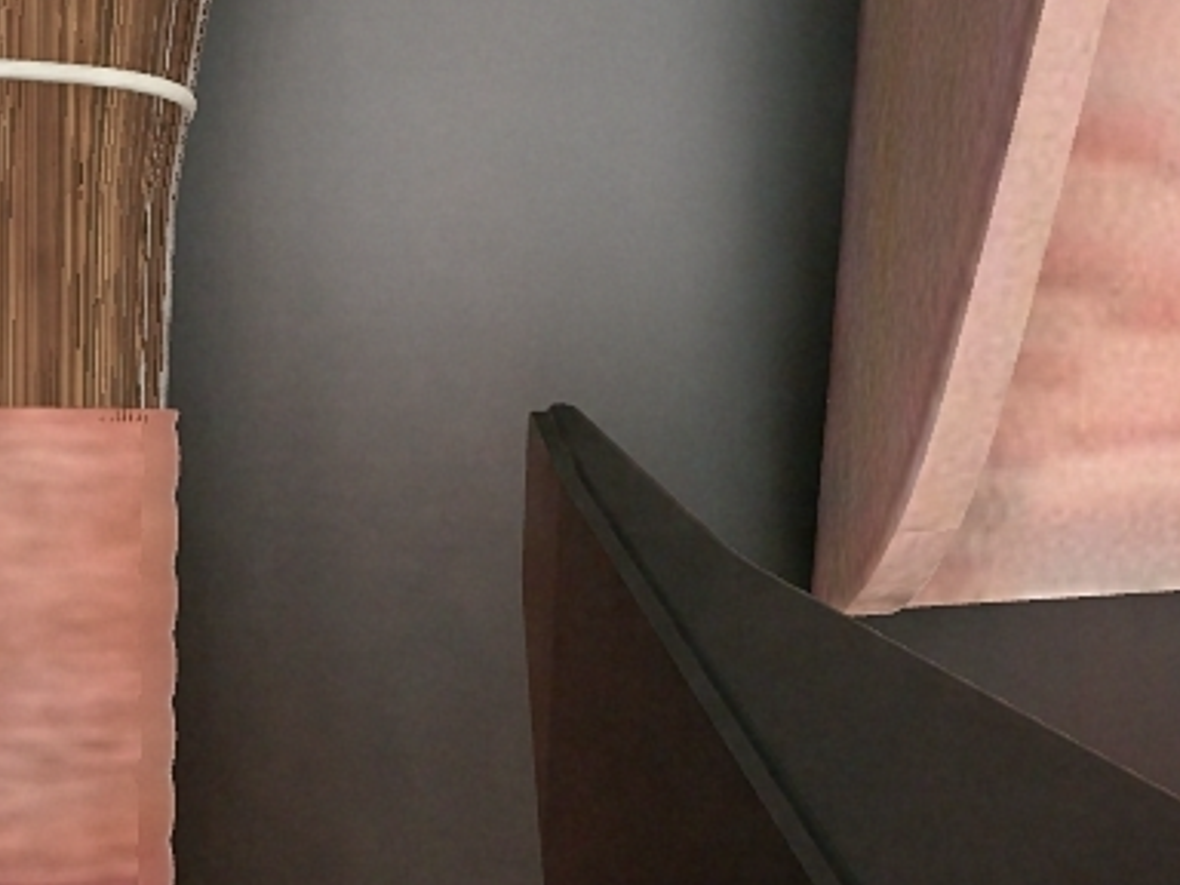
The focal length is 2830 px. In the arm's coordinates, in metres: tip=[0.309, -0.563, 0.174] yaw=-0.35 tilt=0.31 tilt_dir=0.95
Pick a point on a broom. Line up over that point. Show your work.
Broom: pixel (53, 339)
Going straight down, the gripper lands at: (67, 478)
Offset right in the image ≈ -0.001 m
Offset up in the image ≈ 0.011 m
Image right, in the arm's axes = (cos(yaw), sin(yaw)) = (cos(-0.35), sin(-0.35)) = (0.939, -0.343)
Image up, in the arm's axes = (-sin(yaw), cos(yaw)) = (0.343, 0.939)
Move = offset right × image right + offset up × image up = -0.001 × (0.939, -0.343) + 0.011 × (0.343, 0.939) = (0.003, 0.011) m
New position = tip + move = (0.309, -0.563) + (0.003, 0.011) = (0.312, -0.552) m
Length of the move = √(0.003² + 0.011²) = 0.011 m
Lined up to begin with (within 0.02 m)? 0.011 < 0.02, so yes
